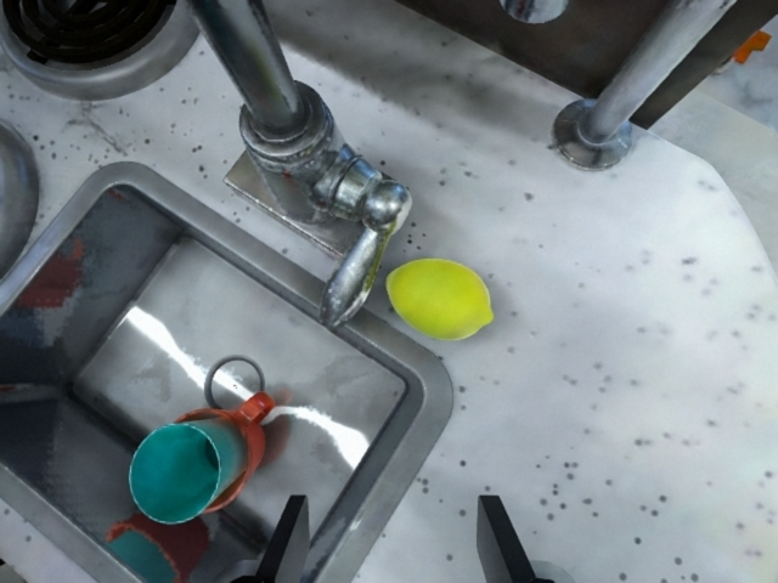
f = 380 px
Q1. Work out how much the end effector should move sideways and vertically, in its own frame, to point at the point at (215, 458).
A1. To line the gripper up with the point at (215, 458) in its own frame, it should move 12.0 cm to the left and 4.4 cm down.

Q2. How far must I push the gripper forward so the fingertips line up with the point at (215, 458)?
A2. Roughly 11.0 cm.

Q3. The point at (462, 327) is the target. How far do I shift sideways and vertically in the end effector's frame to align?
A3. The sideways and vertical offset from the gripper's axis to the point at (462, 327) is 3.2 cm to the right and 6.3 cm up.

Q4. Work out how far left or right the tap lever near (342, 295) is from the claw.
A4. Just about 2.3 cm to the left.

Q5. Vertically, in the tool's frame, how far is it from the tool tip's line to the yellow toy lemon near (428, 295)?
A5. That's 7.7 cm up, gripper frame.

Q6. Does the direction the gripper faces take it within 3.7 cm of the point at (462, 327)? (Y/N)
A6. N.

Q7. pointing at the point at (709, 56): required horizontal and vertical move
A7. About 14.2 cm to the right and 18.4 cm up.

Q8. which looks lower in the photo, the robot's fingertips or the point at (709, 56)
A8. In the photo, the robot's fingertips appear lower than the point at (709, 56).

